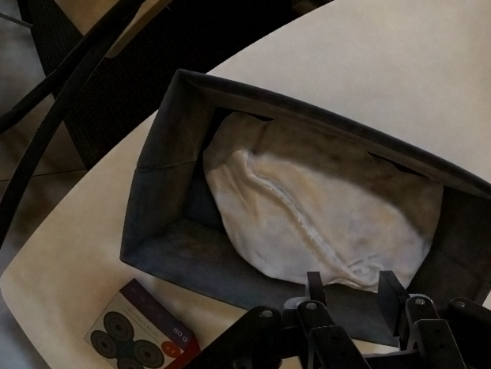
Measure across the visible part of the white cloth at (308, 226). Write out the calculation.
Physical size ≈ 13.3 cm
Opposite edges: (292, 281), (336, 136)
Size in the image = √((336 - 292)² + (281 - 136)²) = 152 px
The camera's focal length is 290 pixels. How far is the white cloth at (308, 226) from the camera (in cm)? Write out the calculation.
Distance from the camera = focal length × physical size / size in the image = 290 × 13.3 / 152 = 25.4 cm
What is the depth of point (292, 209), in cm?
25.2
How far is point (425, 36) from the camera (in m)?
0.279
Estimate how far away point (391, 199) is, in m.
0.254
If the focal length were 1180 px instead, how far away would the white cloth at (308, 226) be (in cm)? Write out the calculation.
Distance from the camera = focal length × physical size / size in the image = 1180 × 13.3 / 152 = 103.2 cm
